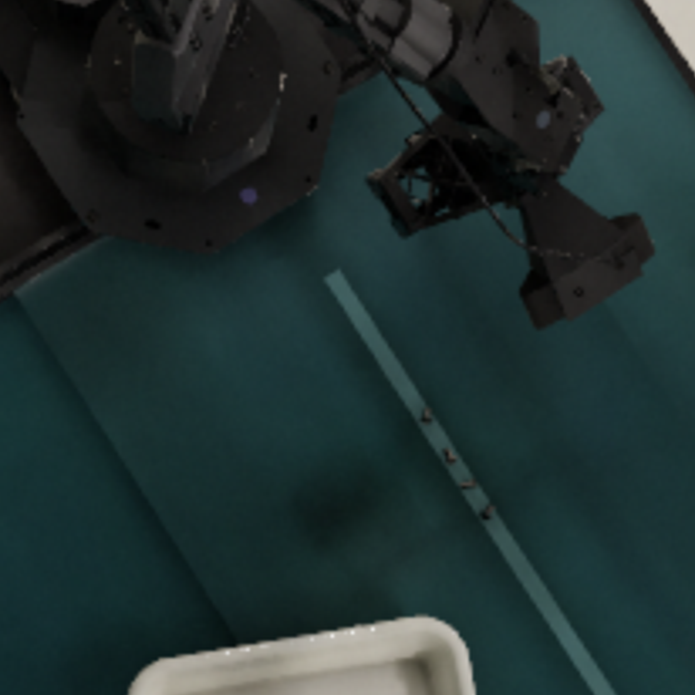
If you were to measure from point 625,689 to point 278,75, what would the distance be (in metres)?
0.469

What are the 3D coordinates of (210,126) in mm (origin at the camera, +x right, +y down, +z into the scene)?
(-87, -140, 1688)

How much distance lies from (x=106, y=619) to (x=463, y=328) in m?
0.309

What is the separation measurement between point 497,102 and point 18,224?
0.420 m

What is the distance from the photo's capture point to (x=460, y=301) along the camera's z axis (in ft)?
5.929

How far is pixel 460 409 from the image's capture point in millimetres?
1796

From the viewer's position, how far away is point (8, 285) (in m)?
1.761

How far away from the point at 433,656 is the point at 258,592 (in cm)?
12.3

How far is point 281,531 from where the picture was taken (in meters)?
1.770

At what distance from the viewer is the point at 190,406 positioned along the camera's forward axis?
1.776m

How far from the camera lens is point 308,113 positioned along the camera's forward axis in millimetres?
1776

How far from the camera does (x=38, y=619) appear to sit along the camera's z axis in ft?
5.727

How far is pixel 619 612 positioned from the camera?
1.786 m

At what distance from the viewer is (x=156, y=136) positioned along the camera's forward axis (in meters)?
1.686

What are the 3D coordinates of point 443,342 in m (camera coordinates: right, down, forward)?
(0.065, -0.003, 1.802)

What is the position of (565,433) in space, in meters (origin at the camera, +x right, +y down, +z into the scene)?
(0.147, 0.058, 1.801)
